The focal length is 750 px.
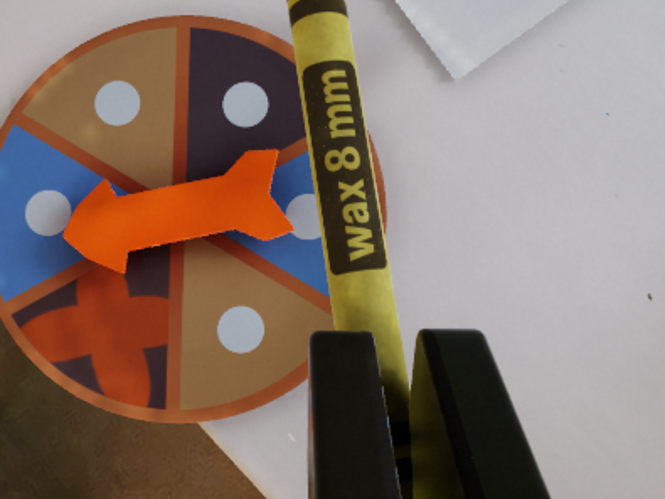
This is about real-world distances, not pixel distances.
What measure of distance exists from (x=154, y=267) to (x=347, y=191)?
0.305 feet

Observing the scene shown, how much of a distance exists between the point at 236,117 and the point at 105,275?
0.049 meters

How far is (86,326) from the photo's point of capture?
0.569ft

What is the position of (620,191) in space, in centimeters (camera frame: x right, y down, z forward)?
(6.9, -1.4, 18.5)

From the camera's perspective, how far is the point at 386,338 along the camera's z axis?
0.301 feet

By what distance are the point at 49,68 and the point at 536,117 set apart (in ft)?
0.390

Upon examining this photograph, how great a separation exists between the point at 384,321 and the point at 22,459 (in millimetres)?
1294

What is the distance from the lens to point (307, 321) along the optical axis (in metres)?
0.177

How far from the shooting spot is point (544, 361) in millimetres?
182

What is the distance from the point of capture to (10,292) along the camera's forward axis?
17.3 cm

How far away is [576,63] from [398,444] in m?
0.129

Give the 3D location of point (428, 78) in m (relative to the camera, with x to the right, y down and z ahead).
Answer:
(0.023, -0.042, 0.184)

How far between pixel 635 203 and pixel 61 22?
147 mm

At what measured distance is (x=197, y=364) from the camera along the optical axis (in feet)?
0.575

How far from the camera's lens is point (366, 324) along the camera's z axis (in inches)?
3.60

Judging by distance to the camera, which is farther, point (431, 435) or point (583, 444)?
point (583, 444)

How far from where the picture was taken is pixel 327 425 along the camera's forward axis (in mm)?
70

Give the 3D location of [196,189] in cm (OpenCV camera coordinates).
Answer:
(-3.1, -1.4, 17.1)

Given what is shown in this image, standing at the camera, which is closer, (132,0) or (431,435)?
(431,435)

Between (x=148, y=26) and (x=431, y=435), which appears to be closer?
(x=431, y=435)

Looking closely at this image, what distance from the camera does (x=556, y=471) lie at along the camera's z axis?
181 mm
